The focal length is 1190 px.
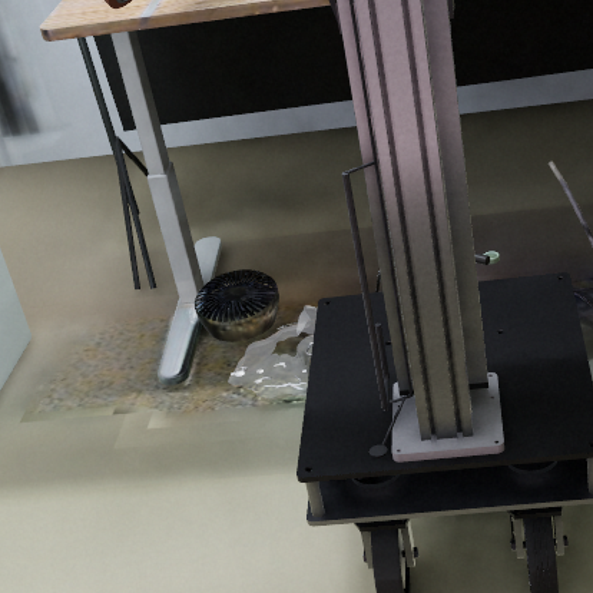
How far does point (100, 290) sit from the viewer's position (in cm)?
321.1

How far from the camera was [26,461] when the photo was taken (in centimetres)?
260.2

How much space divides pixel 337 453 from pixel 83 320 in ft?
4.619

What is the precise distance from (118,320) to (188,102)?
0.590m

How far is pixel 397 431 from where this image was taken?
6.001 ft

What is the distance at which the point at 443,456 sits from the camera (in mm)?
1776

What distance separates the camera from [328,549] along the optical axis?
219.5cm

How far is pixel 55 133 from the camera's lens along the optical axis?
3.987 metres

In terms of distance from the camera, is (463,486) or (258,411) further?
(258,411)

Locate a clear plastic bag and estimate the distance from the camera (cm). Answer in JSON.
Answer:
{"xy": [272, 368], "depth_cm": 265.7}

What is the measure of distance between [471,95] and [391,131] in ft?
7.487

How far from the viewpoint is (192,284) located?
9.721ft

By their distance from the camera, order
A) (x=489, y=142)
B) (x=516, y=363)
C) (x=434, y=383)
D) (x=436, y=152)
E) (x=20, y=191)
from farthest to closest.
(x=20, y=191)
(x=489, y=142)
(x=516, y=363)
(x=434, y=383)
(x=436, y=152)

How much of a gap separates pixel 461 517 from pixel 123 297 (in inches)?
50.79

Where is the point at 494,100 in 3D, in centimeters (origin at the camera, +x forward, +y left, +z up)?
(375.4, -62.6, 61.7)

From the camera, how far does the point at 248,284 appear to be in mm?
2909

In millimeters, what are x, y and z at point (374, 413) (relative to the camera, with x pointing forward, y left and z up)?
(1905, -126, -188)

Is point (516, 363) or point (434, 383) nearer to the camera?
point (434, 383)

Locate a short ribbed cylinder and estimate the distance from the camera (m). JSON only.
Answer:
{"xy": [257, 315], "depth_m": 2.828}
